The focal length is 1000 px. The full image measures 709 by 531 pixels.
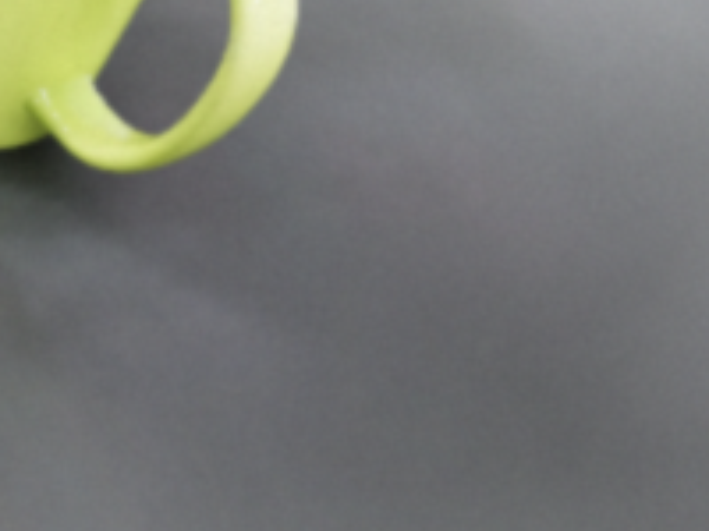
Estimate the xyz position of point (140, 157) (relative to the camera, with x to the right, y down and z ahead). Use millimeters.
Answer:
(-42, -21, 194)

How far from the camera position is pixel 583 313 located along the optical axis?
1.033 feet

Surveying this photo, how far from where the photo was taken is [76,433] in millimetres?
184

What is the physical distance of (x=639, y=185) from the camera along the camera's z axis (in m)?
0.392

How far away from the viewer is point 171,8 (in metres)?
0.291

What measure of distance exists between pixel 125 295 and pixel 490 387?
0.102m

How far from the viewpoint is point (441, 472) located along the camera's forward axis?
0.779 feet

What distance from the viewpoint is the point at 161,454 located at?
0.193 meters

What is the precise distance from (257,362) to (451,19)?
0.215 metres

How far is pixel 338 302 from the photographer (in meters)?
0.253

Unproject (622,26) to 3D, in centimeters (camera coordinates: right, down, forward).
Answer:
(12.0, -11.1, 49.2)

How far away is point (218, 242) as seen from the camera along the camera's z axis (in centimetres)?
24.0

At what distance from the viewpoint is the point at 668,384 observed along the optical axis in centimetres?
31.7

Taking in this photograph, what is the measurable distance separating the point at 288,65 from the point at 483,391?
115mm

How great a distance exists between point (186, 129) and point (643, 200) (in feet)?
0.788

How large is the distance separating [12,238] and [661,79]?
13.70 inches

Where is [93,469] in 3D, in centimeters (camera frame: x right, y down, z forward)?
(-4.8, 3.8, 18.2)
